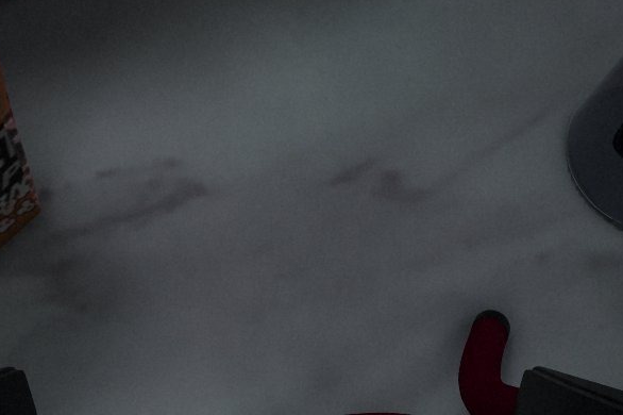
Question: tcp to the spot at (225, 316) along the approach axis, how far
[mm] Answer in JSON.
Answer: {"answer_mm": 163}

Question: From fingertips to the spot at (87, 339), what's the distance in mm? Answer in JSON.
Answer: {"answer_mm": 234}

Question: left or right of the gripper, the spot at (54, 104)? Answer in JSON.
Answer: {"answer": "left"}

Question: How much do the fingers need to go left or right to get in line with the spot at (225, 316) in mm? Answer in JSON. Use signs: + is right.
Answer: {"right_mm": -25}

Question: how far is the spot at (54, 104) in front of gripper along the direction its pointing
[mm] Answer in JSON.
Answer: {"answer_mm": 247}

